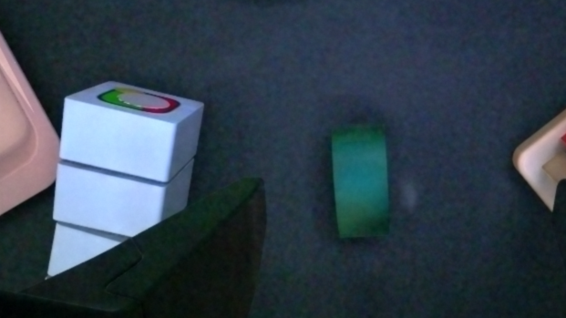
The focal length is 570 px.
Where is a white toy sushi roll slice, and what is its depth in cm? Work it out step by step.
Location: (100, 136)
Edge pixels: (62, 114), (197, 145)
Size in the image = √((197 − 62)² + (145 − 114)²) = 139 px
True size ≈ 4.8 cm
Depth = focal length × true size ÷ size in the image = 570 × 4.8 ÷ 139 = 19.7 cm
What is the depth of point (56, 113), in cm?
22.2
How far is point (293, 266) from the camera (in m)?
0.239
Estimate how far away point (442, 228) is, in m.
0.233
